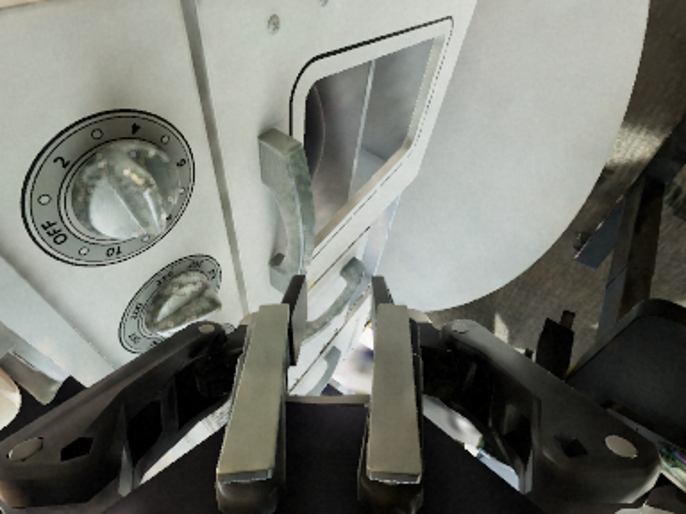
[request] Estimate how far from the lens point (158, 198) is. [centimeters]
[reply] About 11.7 centimeters from the camera.
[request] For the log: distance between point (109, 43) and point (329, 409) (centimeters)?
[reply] Just about 11.3 centimeters.
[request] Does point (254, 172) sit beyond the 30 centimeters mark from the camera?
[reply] No
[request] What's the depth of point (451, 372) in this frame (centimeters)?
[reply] Somewhere near 11.0 centimeters.
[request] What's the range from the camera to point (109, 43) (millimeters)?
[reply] Approximately 100 millimeters.
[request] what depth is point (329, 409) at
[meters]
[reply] The camera is 0.088 meters from point (329, 409).
